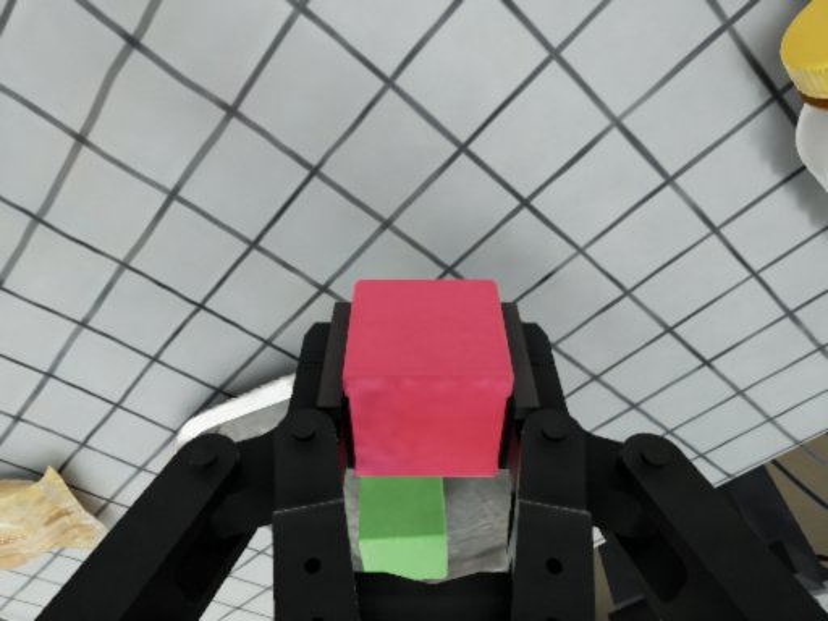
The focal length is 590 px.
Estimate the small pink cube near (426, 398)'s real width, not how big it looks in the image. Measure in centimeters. About 3.5cm.
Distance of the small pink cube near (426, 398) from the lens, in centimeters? Around 12.4cm.
